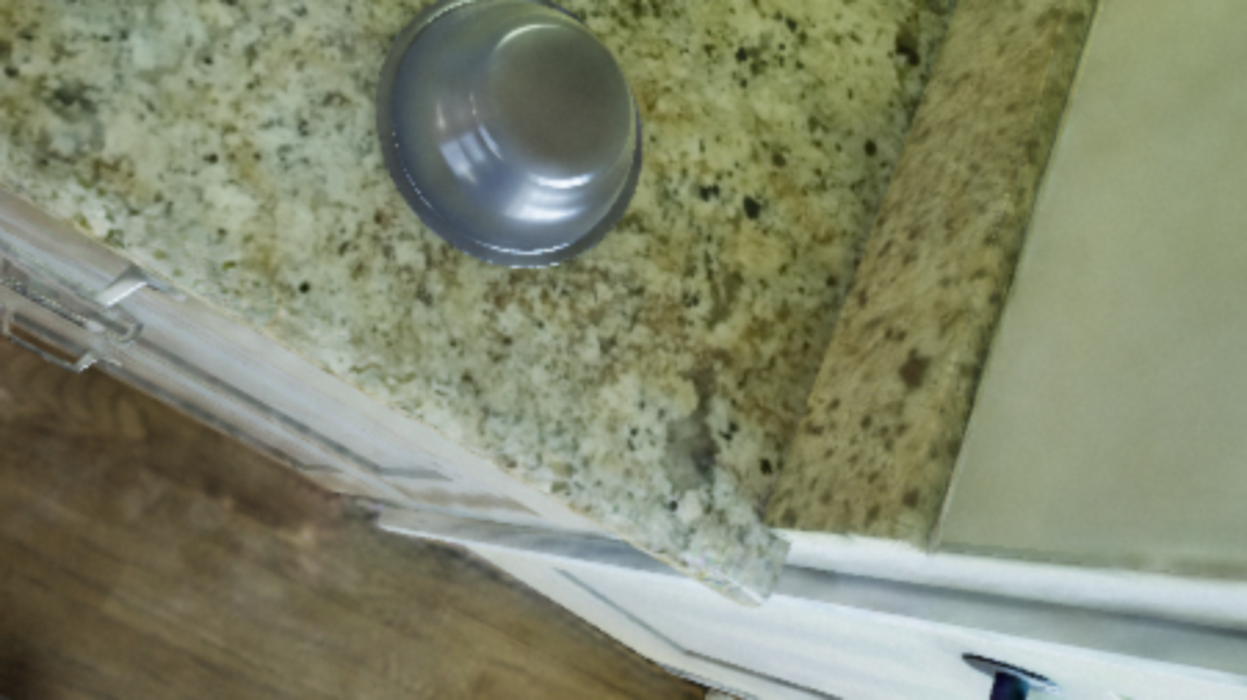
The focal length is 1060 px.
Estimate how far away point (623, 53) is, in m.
0.555
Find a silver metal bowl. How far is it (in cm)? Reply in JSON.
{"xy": [482, 106], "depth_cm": 45.8}
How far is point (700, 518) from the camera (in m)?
0.531
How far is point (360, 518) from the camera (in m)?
1.347
